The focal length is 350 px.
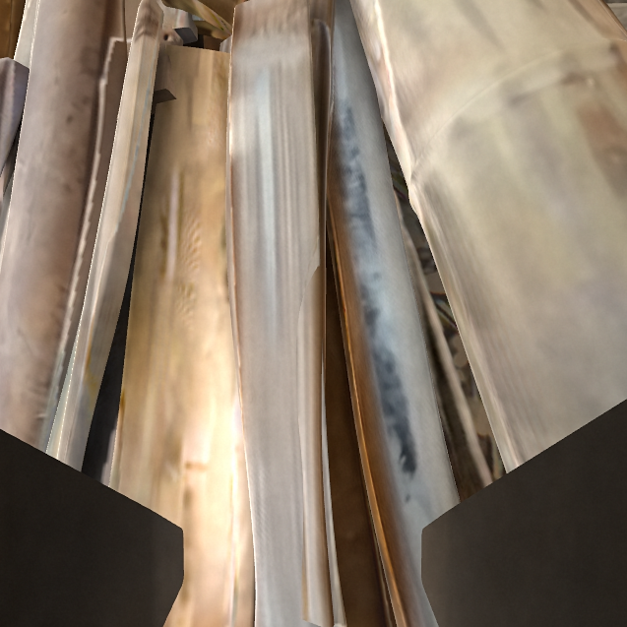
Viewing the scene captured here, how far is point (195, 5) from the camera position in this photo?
17.1 centimetres

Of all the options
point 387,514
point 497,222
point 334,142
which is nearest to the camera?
point 497,222

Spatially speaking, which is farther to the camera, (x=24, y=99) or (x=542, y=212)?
(x=24, y=99)

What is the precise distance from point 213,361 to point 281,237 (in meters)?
0.060

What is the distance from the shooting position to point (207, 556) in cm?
13.8

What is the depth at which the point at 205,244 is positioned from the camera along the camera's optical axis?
0.511 feet

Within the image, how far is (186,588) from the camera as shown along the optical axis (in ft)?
0.444

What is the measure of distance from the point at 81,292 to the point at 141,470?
0.088m

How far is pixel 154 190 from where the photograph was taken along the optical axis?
0.162 meters

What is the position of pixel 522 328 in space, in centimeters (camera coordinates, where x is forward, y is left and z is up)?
(10.8, -6.5, -0.5)

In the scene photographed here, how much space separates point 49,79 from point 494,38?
0.206 m

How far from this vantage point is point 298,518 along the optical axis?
135mm

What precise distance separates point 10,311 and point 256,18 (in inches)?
6.90

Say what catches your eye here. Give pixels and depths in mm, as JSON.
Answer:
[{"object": "pale bamboo strip", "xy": [106, 314], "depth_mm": 135}, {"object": "grey bamboo strip", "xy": [274, 205], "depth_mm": 147}]

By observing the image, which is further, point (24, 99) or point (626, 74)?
point (24, 99)

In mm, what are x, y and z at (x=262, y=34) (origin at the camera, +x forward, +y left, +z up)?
(154, 23, 124)

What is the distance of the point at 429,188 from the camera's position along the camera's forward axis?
0.139 metres

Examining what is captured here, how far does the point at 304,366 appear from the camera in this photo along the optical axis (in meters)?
0.140
